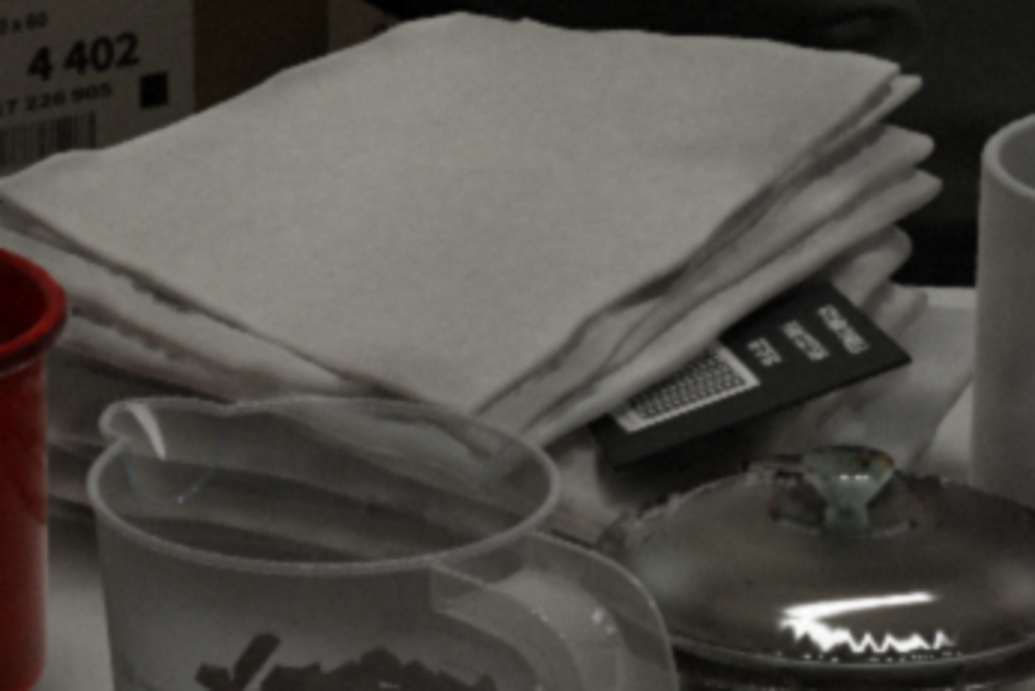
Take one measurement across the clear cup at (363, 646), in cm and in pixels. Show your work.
Real size ≈ 10.1 cm
Opposite edges: (110, 646), (670, 646)
Size in the image = 670 - 110 = 560 px
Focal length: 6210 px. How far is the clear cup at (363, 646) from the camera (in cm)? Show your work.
Depth = focal length * real size / size in the image = 6210 * 10.1 / 560 = 112.0 cm
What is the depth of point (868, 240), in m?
1.311
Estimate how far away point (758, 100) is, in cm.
132.0
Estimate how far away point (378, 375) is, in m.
1.229
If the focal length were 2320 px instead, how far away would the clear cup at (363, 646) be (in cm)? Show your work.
Depth = focal length * real size / size in the image = 2320 * 10.1 / 560 = 41.8 cm
